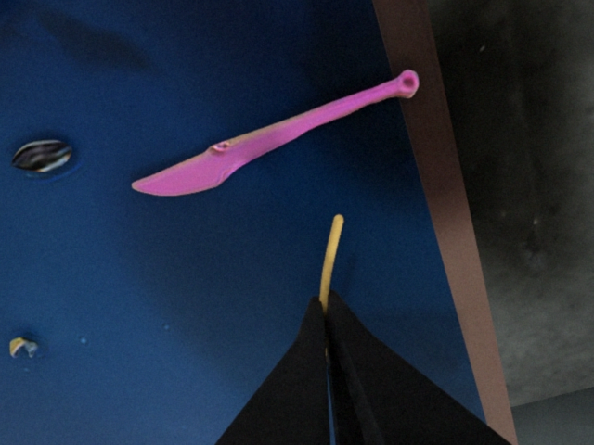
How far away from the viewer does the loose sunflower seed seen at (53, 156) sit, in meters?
0.12 meters
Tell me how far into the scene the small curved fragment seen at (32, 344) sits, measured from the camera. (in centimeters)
17 centimeters
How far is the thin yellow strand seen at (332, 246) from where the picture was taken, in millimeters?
107 millimeters
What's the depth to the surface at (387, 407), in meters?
0.06 meters
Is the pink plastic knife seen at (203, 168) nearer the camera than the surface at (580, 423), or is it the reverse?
the pink plastic knife seen at (203, 168)
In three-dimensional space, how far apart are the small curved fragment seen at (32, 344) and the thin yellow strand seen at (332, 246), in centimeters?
16 centimeters
